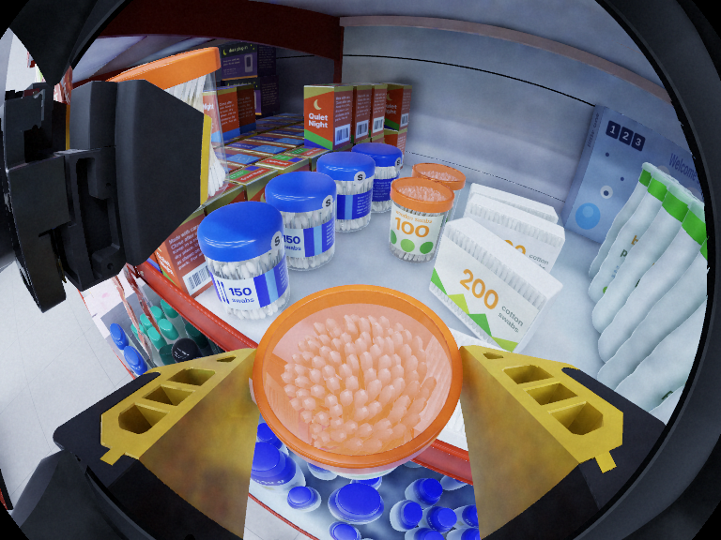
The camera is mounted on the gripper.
**Question:** how far is point (524, 380) from point (468, 48) in real life
[A] 55.7 cm
[B] 90.6 cm
[C] 147.3 cm
[D] 34.2 cm
**Answer:** [A] 55.7 cm

**Question:** Estimate the real-world distance between point (497, 111) and point (250, 191).
[A] 21.5 cm
[B] 44.6 cm
[C] 92.6 cm
[D] 192.4 cm
**Answer:** [B] 44.6 cm

**Question:** Order point (621, 288) and point (468, 48) by distance to the camera: which is closest?
[A] point (468, 48)
[B] point (621, 288)
**Answer:** [B] point (621, 288)

**Question:** Depth reading at point (497, 111)?
[A] 24.3 cm
[B] 44.1 cm
**Answer:** [B] 44.1 cm

